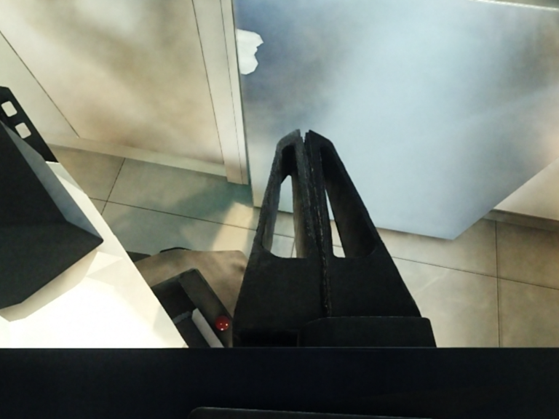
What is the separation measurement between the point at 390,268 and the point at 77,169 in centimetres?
138.4

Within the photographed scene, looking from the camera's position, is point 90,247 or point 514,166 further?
point 514,166

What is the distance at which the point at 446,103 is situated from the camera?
2.203 ft

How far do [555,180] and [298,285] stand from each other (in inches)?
44.33

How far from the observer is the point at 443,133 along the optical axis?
744mm

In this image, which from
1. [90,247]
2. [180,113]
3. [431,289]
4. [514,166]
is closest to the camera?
[90,247]

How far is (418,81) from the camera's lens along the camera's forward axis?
637 mm

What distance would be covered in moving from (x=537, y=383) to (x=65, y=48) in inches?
39.84

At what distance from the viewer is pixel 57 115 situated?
110.7 cm

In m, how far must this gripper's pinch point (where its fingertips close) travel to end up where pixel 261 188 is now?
0.971

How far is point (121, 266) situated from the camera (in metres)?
0.244

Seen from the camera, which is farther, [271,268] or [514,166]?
[514,166]

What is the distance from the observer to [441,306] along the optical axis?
1126 millimetres

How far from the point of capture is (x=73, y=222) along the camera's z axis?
0.204 meters

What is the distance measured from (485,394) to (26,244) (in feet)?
0.652

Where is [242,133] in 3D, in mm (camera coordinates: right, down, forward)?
(-97, -195, 1014)

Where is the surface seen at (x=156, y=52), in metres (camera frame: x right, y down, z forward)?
(-0.251, -0.323, 0.805)

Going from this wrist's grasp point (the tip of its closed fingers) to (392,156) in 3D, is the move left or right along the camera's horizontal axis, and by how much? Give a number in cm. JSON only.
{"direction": "right", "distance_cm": 23.2}

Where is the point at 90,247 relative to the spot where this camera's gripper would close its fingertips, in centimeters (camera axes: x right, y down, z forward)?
(-11.7, 4.3, 10.1)

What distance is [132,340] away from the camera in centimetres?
29.7

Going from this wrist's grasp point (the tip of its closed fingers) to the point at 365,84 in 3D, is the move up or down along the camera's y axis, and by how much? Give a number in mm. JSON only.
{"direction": "up", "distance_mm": 189}

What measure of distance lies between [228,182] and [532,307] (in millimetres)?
961

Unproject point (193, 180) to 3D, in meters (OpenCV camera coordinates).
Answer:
(-0.277, -0.095, 1.272)

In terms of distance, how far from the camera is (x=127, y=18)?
740 mm

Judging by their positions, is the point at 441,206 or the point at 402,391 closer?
the point at 402,391

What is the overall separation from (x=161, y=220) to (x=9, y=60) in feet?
1.821

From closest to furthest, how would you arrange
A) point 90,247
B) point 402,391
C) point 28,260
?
point 402,391 → point 28,260 → point 90,247
